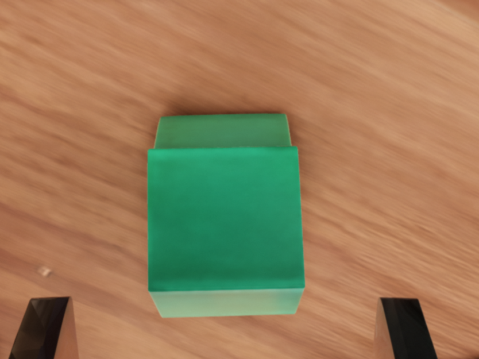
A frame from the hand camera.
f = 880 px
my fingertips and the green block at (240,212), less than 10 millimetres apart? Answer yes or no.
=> no
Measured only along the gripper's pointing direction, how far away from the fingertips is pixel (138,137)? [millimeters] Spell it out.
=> fifty-six millimetres
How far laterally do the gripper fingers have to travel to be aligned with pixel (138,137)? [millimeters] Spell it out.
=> left twenty-one millimetres
